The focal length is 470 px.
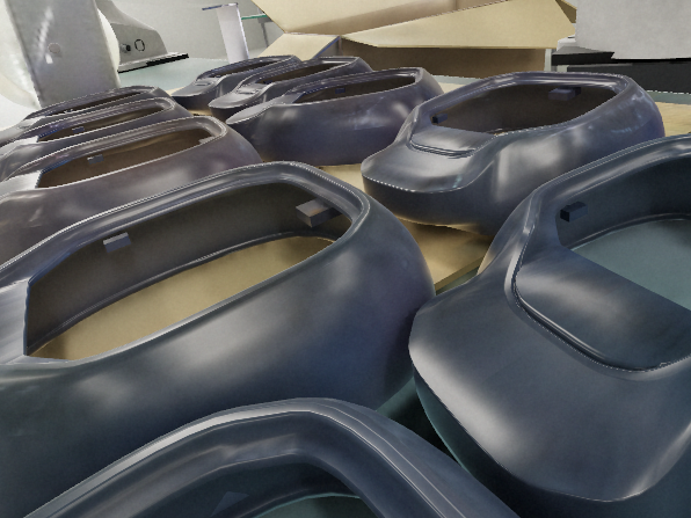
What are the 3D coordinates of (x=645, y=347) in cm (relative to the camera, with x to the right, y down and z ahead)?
(4.3, 1.2, 6.8)

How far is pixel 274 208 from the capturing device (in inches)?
6.28

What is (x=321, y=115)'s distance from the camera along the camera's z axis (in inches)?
8.43

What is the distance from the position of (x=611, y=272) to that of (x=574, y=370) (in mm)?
23

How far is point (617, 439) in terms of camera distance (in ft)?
0.20

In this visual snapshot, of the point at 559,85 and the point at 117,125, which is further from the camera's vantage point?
the point at 117,125

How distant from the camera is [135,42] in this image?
880 millimetres

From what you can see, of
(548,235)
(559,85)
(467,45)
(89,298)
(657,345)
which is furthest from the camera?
(467,45)

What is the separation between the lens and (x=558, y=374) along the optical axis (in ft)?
0.23

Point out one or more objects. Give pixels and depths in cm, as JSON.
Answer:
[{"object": "grey rectangular plate", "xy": [66, 61], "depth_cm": 36.6}]

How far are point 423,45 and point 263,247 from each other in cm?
56.3

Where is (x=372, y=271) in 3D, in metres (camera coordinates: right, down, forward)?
(0.005, 0.002, 0.092)

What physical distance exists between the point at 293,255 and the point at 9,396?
9.0 cm

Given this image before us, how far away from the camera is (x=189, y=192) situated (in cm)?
13.7

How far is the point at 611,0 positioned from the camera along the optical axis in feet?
1.11

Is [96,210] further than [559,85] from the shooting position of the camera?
No

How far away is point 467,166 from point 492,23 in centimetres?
73.9

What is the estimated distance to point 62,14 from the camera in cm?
34.9
